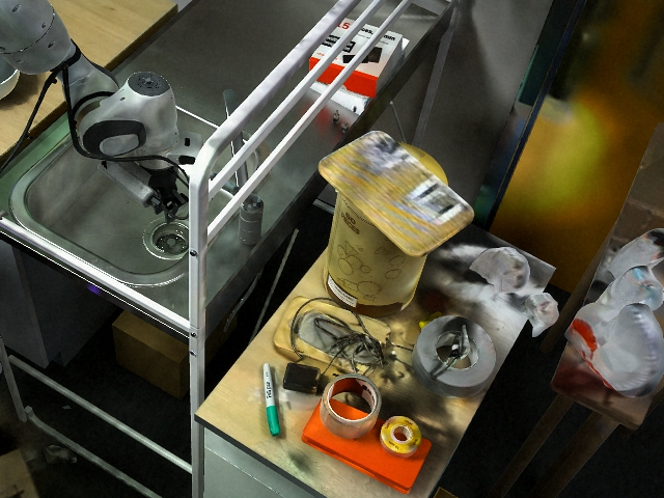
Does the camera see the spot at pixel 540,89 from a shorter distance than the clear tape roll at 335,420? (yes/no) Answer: No
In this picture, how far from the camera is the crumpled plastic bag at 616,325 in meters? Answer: It's roughly 1.64 m from the lens.
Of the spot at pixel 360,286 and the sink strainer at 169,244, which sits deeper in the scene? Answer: The sink strainer at 169,244 is more distant.
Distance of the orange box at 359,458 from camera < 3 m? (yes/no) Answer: Yes
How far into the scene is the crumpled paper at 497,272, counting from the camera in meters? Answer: That's 1.69 m.
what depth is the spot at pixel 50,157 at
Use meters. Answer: Depth: 1.79 m.
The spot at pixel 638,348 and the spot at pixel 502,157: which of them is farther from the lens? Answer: It would be the spot at pixel 502,157.
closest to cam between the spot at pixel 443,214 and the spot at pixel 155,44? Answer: The spot at pixel 443,214, by the look of it.
